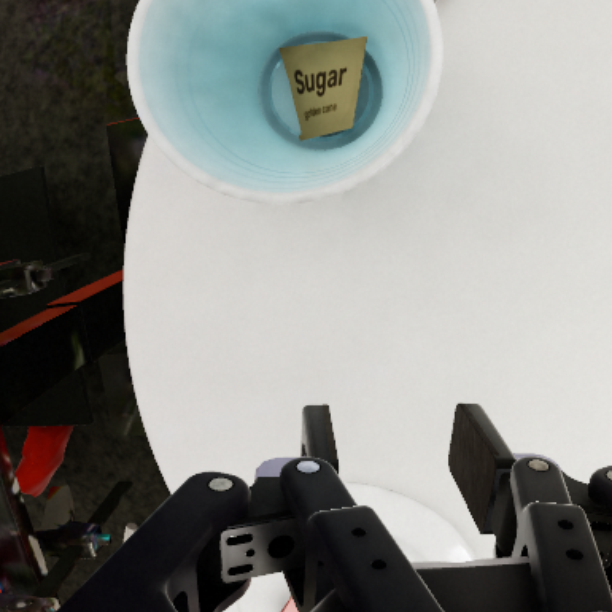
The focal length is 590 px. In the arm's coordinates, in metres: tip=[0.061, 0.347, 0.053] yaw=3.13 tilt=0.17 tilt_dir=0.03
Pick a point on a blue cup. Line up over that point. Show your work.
Blue cup: at (209, 46)
Where the gripper would land: (390, 312)
Gap right in the picture ≈ -0.075 m
Gap up in the picture ≈ 0.122 m
Picture right, in the arm's axes = (cos(yaw), sin(yaw)) = (cos(3.13), sin(3.13)) = (-1.000, 0.012)
Picture up, in the arm's axes = (-sin(yaw), cos(yaw)) = (-0.012, -1.000)
Move = gap right * picture right + gap up * picture up = -0.075 * (-1.000, 0.012) + 0.122 * (-0.012, -1.000) = (0.074, -0.123) m
New position = tip + move = (0.061, 0.347) + (0.074, -0.123) = (0.135, 0.224) m
Distance to move = sqrt(0.074^2 + (-0.123)^2) = 0.144 m
Lined up already (within 0.02 m)? 0.144 >= 0.02, so no
